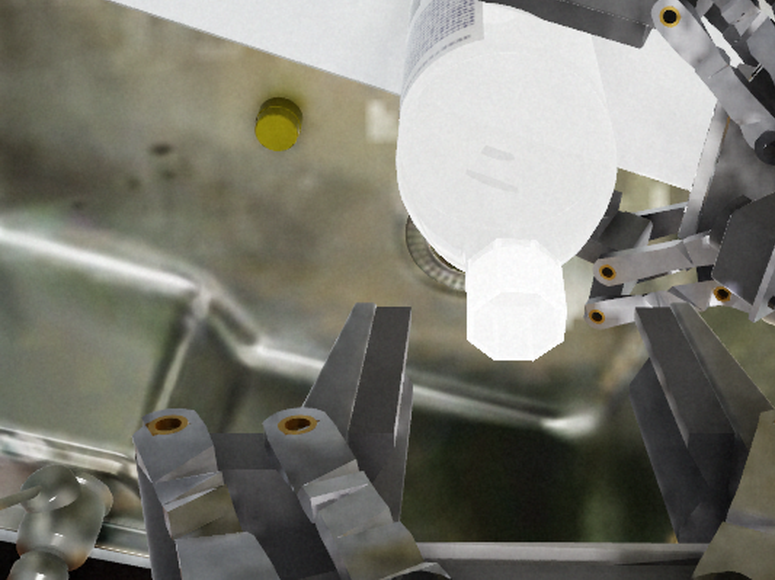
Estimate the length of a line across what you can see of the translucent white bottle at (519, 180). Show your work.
Real span ≈ 6.1 cm
Edges: (397, 173), (613, 187)
Span in the image = √((613 - 397)² + (187 - 173)²) = 216 px
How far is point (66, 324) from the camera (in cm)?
68.2
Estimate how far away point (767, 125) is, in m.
0.269
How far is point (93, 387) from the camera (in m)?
0.654
